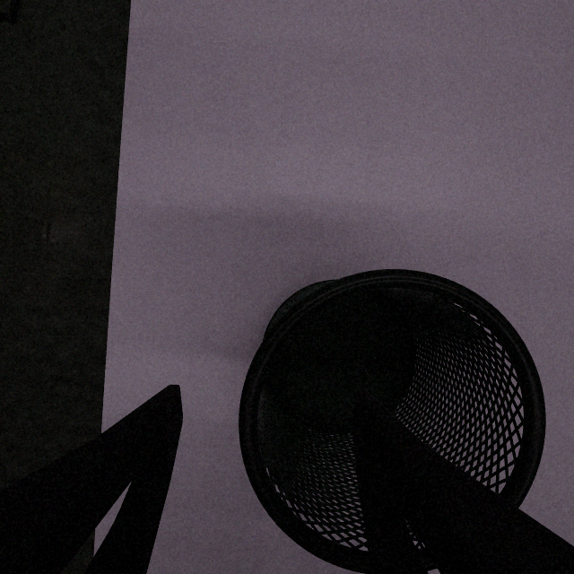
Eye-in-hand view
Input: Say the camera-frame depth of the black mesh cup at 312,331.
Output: 204 mm
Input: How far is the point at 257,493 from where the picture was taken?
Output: 108 mm
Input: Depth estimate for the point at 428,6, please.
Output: 201 mm
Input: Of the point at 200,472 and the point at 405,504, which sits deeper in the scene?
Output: The point at 200,472
